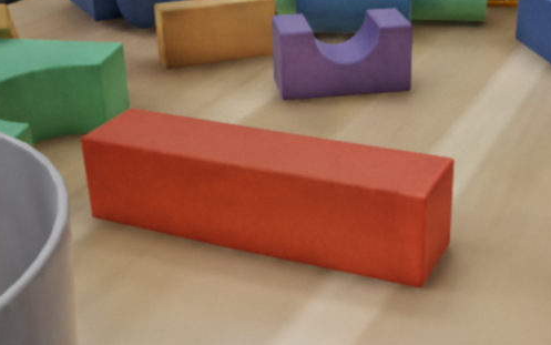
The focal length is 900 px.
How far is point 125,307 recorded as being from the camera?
330 mm

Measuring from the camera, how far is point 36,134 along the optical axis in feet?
1.537

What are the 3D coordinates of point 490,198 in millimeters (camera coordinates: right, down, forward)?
(96, 11, 397)

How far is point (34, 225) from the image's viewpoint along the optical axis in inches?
6.57

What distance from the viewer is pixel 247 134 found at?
373 millimetres

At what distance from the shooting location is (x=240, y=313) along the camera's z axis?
12.76 inches

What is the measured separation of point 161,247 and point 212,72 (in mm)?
215

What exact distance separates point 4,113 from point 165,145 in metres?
0.123

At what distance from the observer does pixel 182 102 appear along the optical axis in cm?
51.7

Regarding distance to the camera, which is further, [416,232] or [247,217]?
[247,217]

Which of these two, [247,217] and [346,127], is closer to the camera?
[247,217]

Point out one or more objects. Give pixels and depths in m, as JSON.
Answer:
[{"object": "flat orange block", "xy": [197, 33], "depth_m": 0.567}, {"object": "purple arch block", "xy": [332, 68], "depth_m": 0.509}, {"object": "long red block", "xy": [367, 209], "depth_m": 0.329}]

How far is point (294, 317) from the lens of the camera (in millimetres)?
320

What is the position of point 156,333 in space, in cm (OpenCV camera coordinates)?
(-4.1, 5.6, 31.5)

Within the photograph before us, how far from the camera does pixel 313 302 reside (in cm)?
32.9

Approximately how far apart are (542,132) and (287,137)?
0.162m

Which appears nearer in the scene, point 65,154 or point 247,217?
point 247,217

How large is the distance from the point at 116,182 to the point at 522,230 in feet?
0.556
